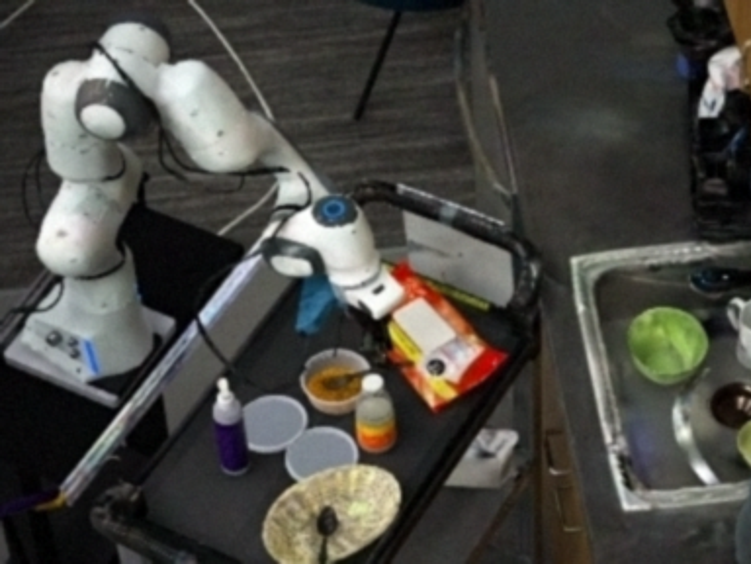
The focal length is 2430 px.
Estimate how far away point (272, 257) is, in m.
3.778
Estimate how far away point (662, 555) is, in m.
3.783
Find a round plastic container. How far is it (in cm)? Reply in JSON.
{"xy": [317, 365], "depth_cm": 405.8}
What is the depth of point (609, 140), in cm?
438.6
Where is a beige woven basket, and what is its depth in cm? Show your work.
Location: (351, 519)
Edge pixels: (266, 547), (396, 482)
Apparent span = √((396 − 266)² + (547 − 482)²) = 145 px
Actual span ≈ 23.6 cm
Depth = focal length × actual span / apparent span = 2430 × 23.6 / 145 = 395.5 cm
